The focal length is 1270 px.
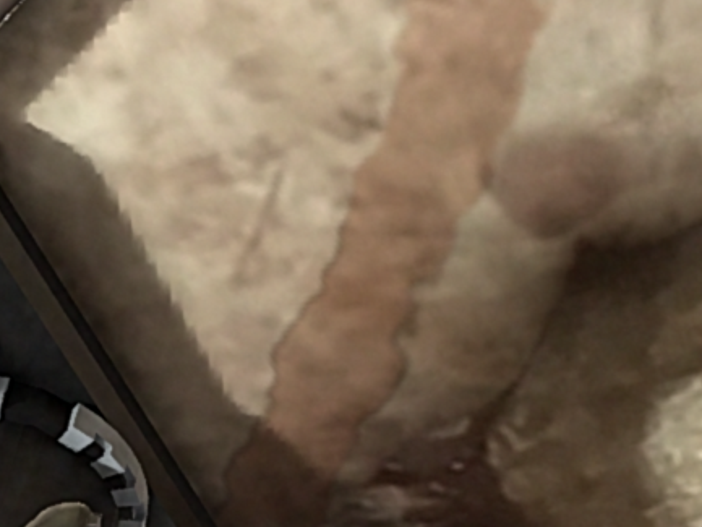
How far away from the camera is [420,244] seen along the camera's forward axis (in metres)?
0.30

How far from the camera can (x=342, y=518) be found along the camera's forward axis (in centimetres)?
35.9

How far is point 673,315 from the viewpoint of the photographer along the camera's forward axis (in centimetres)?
31.4

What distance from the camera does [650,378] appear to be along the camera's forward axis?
0.33 meters

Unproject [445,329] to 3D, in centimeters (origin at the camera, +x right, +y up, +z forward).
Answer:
(2.3, -1.6, 31.8)

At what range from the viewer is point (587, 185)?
0.956ft

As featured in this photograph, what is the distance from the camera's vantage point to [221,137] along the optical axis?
0.28 meters

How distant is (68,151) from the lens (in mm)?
288

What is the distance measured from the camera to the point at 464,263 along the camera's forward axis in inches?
12.02

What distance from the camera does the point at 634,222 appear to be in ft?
0.98
